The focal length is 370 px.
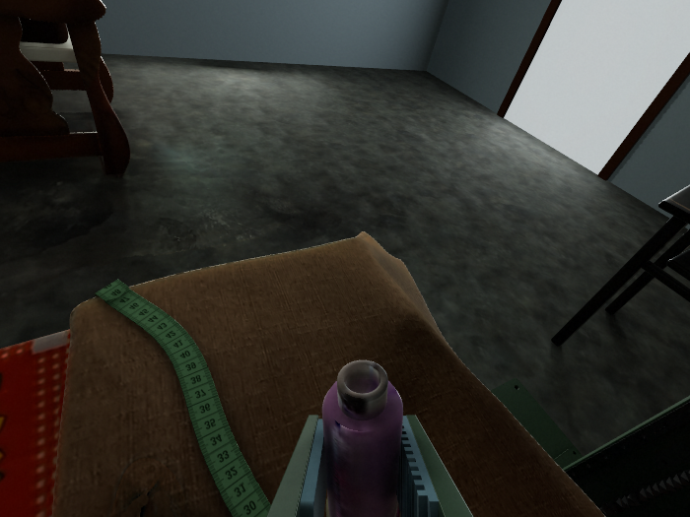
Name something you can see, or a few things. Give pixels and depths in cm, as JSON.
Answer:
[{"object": "purple cylinder", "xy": [360, 416], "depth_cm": 9.9}, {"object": "green tape measure", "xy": [226, 459], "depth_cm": 20.7}]

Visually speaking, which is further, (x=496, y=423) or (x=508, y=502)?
(x=496, y=423)

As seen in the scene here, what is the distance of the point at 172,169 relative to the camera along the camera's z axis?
165.6cm

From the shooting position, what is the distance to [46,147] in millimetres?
1378

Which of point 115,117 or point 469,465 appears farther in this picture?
point 115,117

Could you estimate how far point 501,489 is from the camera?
0.747 feet

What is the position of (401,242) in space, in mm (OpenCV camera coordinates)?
(250, -71, 1600)

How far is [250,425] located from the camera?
0.741 ft

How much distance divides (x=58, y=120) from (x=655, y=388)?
2.343 m

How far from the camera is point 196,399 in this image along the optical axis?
0.737 ft

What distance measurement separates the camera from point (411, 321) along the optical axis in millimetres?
315

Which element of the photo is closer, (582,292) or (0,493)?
(0,493)

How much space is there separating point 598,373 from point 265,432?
1.444 m

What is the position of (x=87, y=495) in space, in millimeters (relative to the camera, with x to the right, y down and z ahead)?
(-127, 117, 184)

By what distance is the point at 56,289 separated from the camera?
3.631 ft

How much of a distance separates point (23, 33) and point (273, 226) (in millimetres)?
1000

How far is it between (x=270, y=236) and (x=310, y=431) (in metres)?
1.384

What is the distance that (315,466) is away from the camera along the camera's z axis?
95mm
